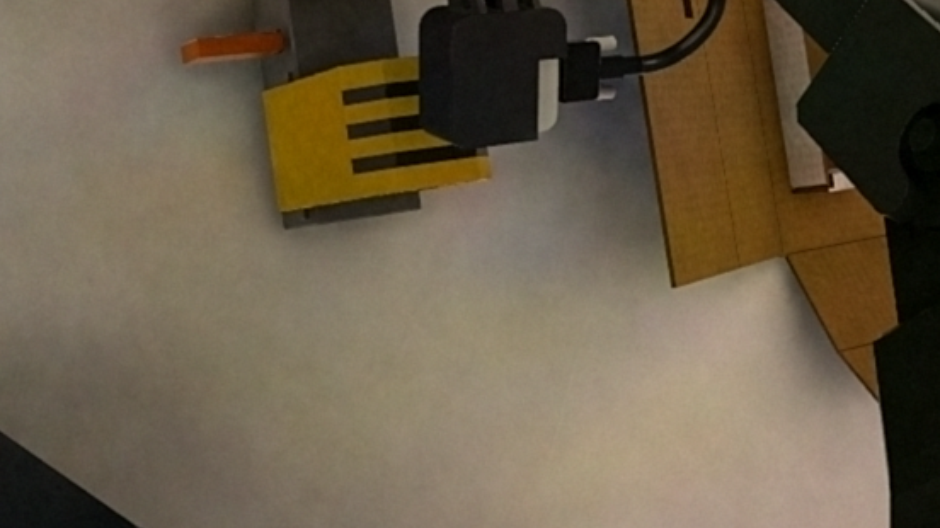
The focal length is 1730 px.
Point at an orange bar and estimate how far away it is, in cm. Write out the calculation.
Location: (198, 46)
Endpoints: (180, 52), (284, 42)
Size in the image = sqrt((284 - 180)**2 + (52 - 42)**2) = 104 px
True size ~ 4.2 cm
Distance from the camera = focal length * true size / size in the image = 1730 * 4.2 / 104 = 69.9 cm
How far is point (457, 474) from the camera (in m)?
0.753
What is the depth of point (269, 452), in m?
0.712
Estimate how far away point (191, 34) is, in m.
0.719
